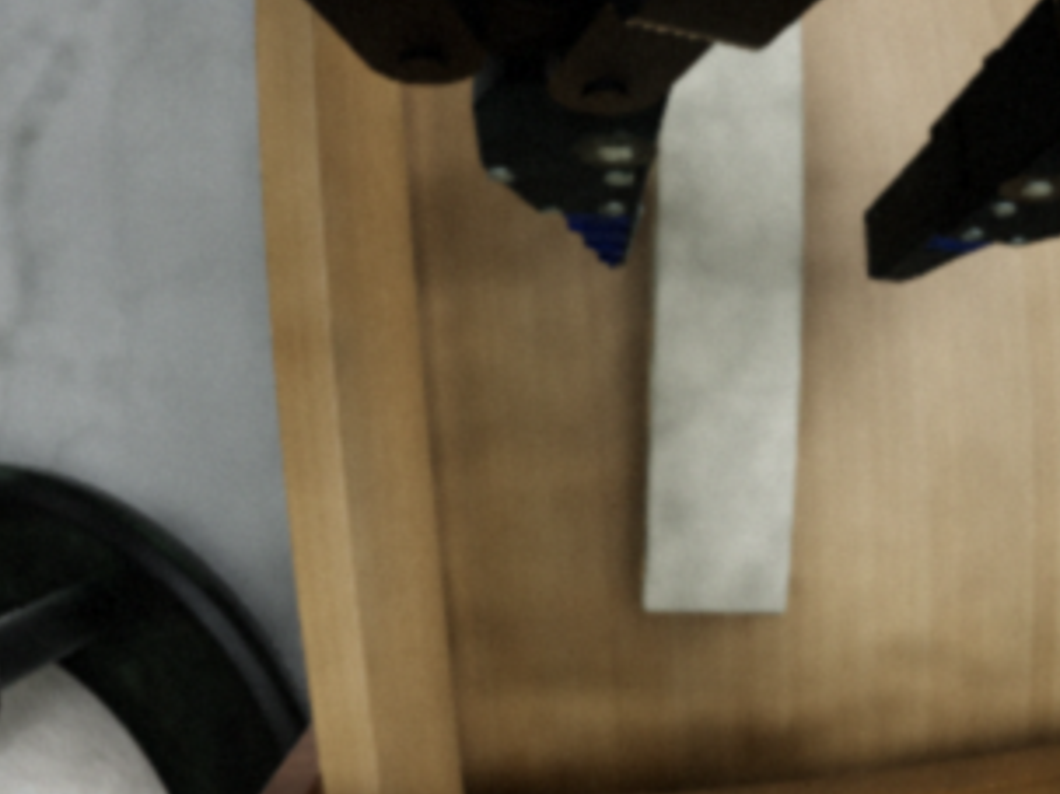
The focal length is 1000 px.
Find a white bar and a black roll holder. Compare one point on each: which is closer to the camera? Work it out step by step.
White bar: pixel (746, 341), depth ~ 19.1 cm
Black roll holder: pixel (215, 690), depth ~ 24.8 cm
Depths: 19.1 < 24.8
Closer: white bar
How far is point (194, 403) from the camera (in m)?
0.250
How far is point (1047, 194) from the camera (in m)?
0.117
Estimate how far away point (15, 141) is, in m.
0.244
